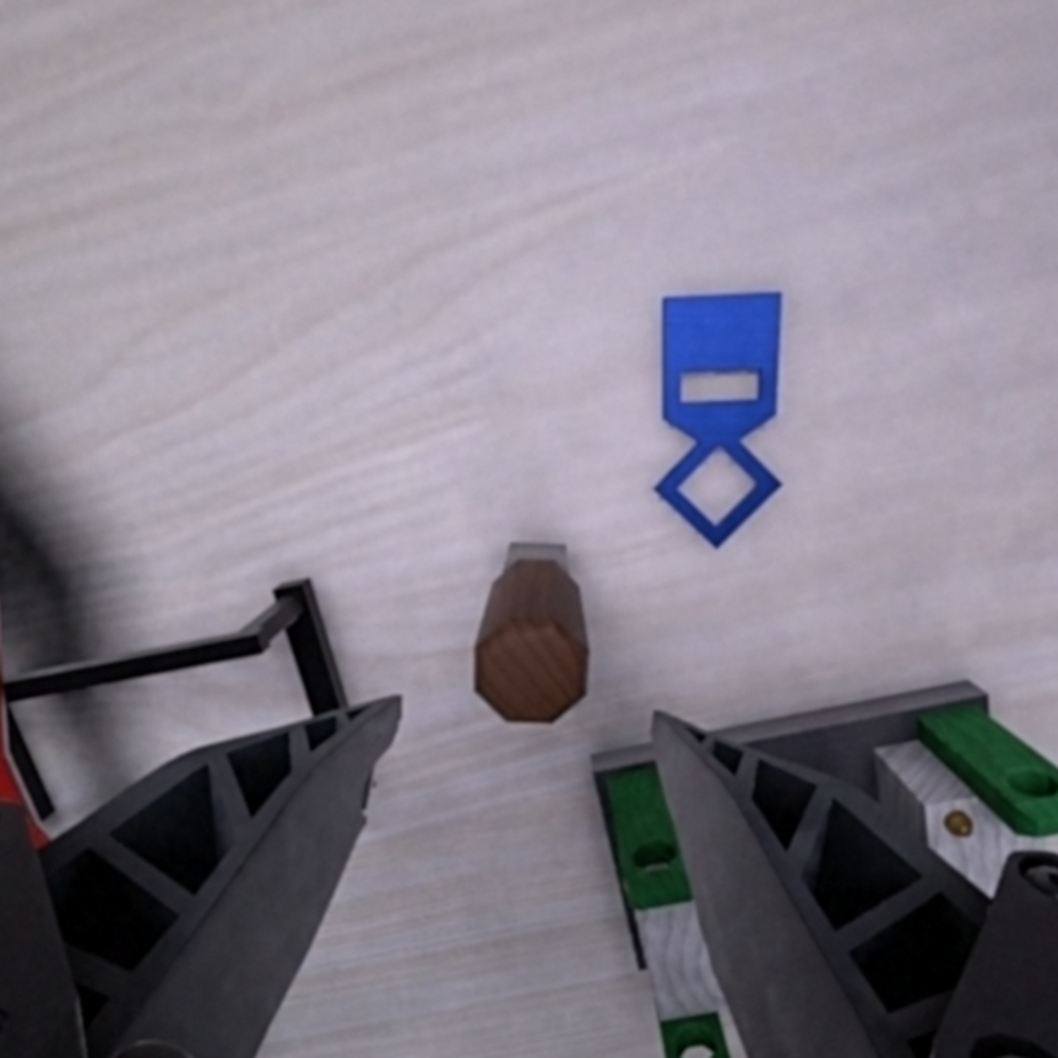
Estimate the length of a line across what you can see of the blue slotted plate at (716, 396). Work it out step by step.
True size ≈ 7.5 cm
Edges: (716, 293), (718, 547)
Size in the image = sqrt((718 - 716)^2 + (547 - 293)^2) = 254 px
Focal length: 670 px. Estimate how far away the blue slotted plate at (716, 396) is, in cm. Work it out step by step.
Depth = focal length * true size / size in the image = 670 * 7.5 / 254 = 19.8 cm
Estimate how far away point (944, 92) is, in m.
0.181
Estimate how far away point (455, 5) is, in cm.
17.7
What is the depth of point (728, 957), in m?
0.076
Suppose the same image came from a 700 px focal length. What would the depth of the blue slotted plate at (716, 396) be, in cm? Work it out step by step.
Depth = focal length * true size / size in the image = 700 * 7.5 / 254 = 20.7 cm
